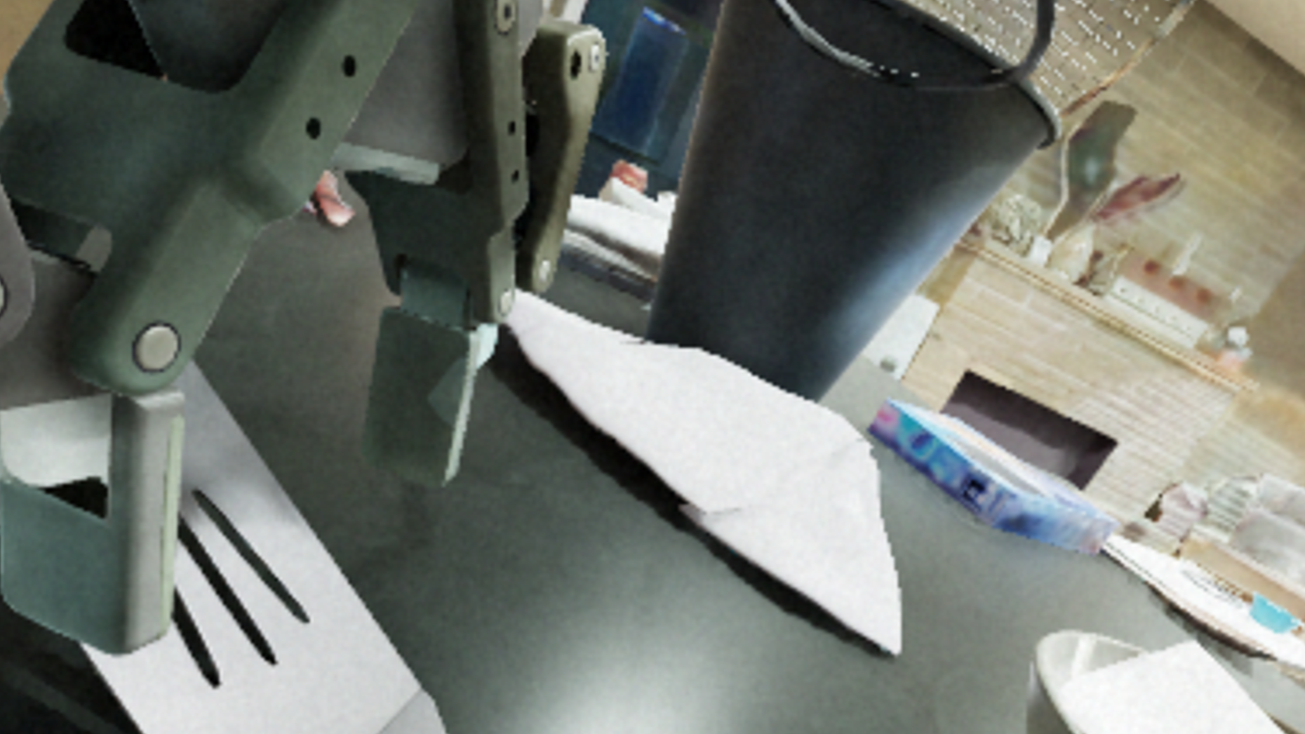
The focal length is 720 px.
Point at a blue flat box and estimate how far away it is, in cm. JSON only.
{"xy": [906, 426], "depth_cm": 63.9}
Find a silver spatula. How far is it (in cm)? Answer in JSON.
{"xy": [342, 725], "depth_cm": 14.5}
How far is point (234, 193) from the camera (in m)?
0.079
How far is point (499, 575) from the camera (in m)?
0.224
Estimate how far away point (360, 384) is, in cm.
30.0
